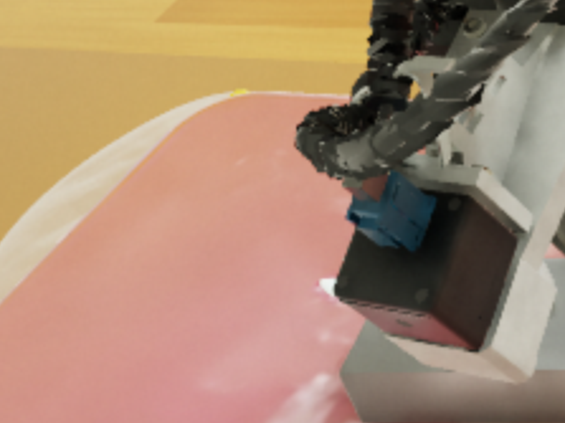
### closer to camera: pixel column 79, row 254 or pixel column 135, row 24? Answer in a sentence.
Measured from the camera, the closer of pixel column 79, row 254 and pixel column 135, row 24 is pixel column 79, row 254.

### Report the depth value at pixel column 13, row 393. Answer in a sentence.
Pixel column 13, row 393 has a depth from the camera of 62.6 cm.

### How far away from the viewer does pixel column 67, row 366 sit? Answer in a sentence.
From the lens, pixel column 67, row 366 is about 62.7 cm away.

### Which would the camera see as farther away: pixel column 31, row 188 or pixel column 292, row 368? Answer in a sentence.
In terms of distance to the camera, between pixel column 31, row 188 and pixel column 292, row 368 the larger belongs to pixel column 31, row 188.

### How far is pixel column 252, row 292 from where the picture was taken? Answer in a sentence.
Judging by eye, pixel column 252, row 292 is 62.1 cm from the camera.

